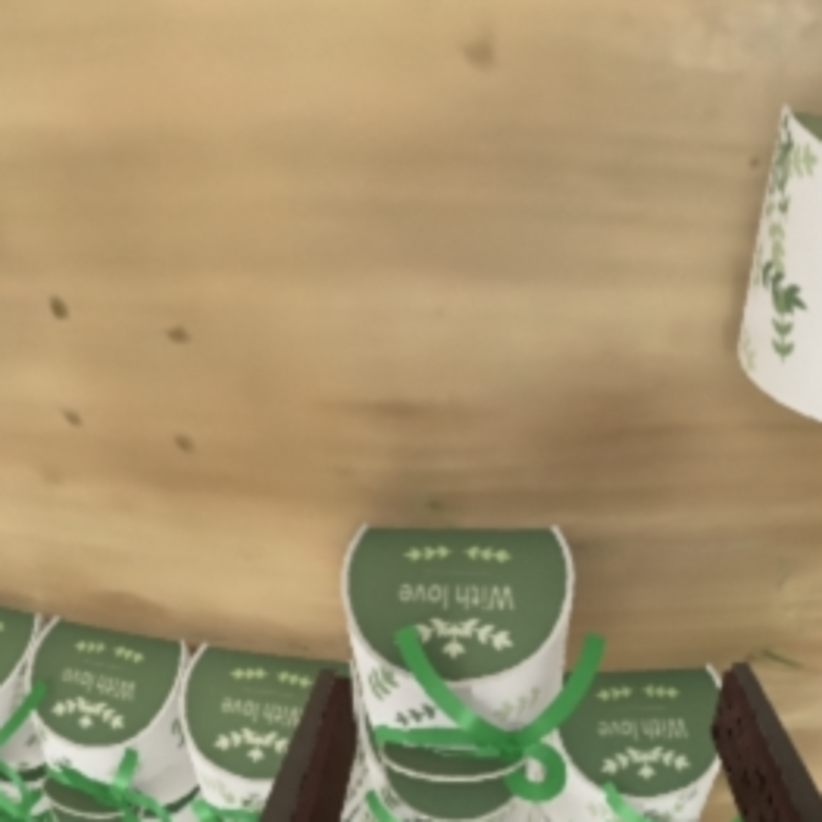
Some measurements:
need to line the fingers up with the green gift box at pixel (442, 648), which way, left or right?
Left.

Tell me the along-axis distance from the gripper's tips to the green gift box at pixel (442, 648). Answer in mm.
62 millimeters.

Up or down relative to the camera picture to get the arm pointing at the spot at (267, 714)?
Down.

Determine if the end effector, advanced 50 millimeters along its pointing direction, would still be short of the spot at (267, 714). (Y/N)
Y.

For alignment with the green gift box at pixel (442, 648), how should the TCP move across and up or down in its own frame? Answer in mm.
Left: 24 millimeters; down: 28 millimeters.

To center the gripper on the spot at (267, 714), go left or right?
Left.

